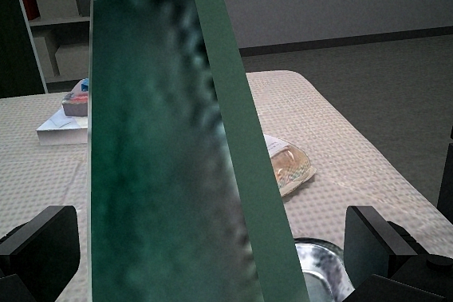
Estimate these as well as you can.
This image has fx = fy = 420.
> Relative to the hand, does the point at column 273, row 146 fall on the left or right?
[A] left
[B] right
B
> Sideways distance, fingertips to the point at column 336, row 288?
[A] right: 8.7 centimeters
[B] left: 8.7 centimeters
A
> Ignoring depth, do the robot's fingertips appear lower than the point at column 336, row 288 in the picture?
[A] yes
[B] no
B
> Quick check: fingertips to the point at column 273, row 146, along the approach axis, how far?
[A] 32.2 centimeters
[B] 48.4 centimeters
A
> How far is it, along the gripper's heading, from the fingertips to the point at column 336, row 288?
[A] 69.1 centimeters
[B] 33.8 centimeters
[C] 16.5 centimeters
C
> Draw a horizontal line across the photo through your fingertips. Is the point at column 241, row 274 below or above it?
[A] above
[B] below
B
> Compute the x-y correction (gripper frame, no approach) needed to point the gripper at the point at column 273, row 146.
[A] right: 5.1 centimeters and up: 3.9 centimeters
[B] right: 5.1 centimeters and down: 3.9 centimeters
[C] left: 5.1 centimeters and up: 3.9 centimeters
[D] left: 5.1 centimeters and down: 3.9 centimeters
B
